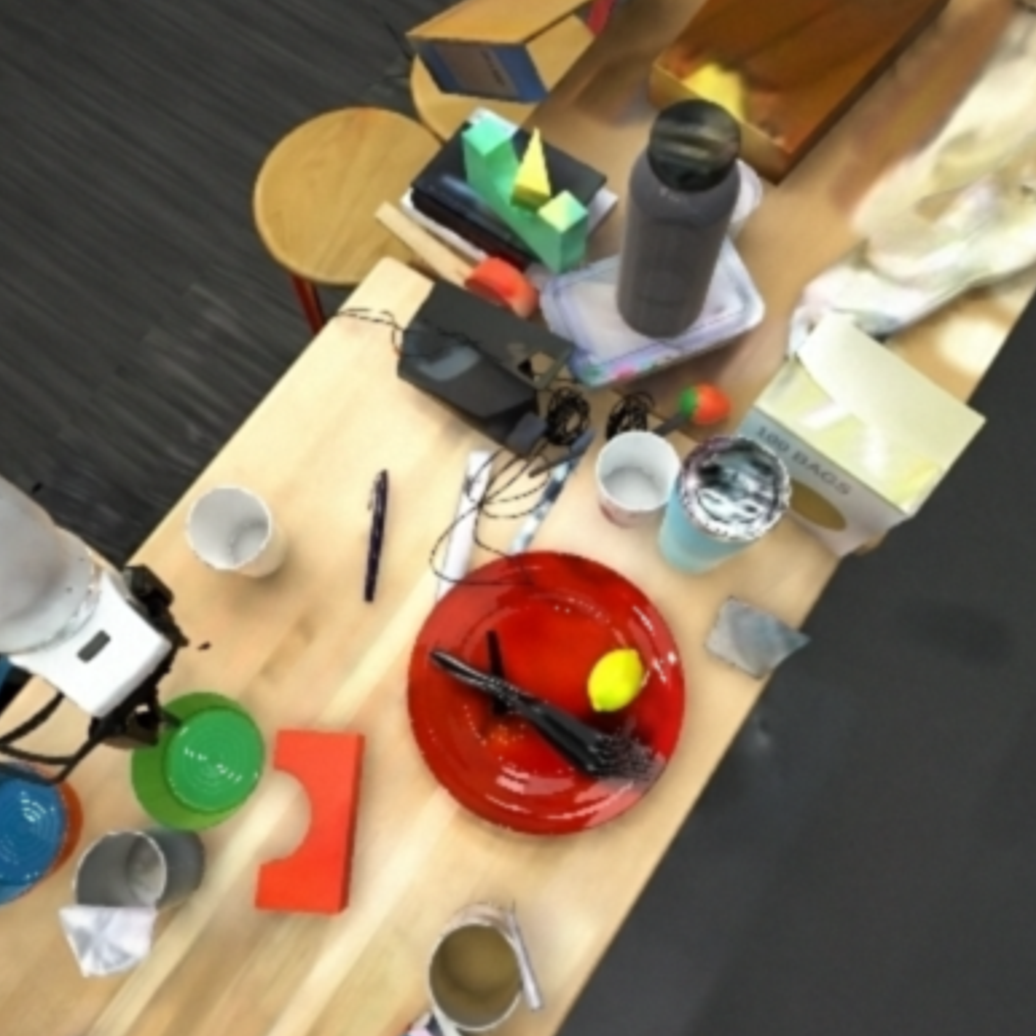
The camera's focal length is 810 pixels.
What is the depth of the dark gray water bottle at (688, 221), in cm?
66.5
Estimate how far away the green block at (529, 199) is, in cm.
80.1
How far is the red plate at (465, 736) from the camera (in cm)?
74.4
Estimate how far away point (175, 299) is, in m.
2.065
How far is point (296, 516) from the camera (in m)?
0.841
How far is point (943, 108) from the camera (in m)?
0.957
